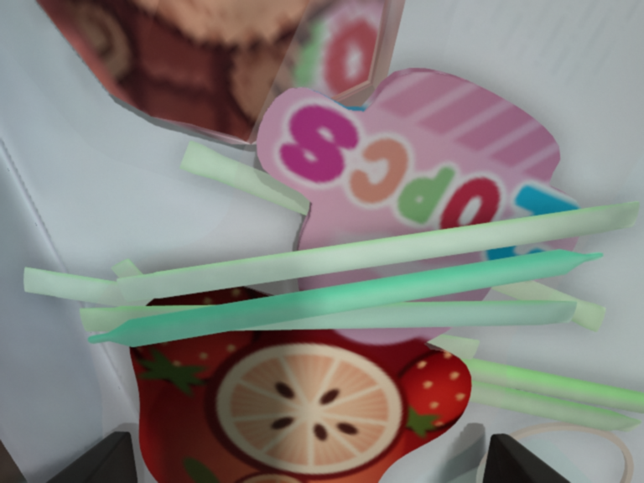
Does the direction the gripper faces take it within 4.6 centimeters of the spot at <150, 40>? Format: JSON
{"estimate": false}

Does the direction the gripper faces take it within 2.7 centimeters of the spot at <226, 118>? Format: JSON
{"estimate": false}

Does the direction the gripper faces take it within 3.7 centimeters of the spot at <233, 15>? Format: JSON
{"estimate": false}

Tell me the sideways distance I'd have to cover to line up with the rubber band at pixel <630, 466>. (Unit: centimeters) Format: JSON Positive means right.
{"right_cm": 6.6}

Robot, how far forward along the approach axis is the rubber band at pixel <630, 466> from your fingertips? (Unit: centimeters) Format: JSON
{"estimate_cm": 0.7}

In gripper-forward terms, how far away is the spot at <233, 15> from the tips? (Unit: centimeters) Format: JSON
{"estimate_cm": 0.7}

